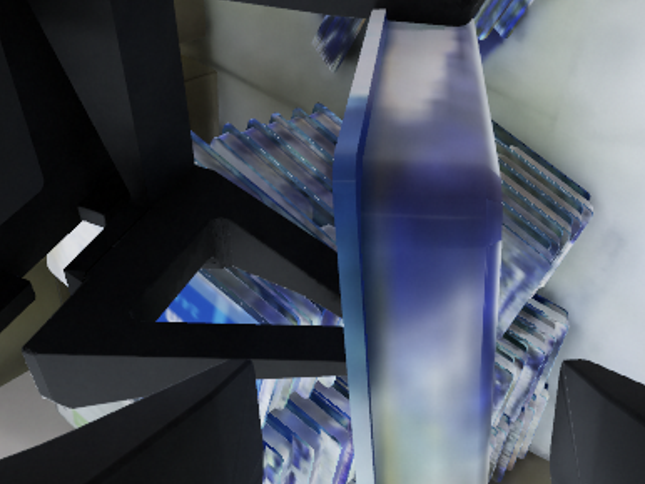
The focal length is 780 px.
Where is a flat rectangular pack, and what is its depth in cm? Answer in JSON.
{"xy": [438, 204], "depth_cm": 6.5}
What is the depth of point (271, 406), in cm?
38.0
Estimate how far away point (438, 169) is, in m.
0.07
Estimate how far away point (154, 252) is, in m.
0.17
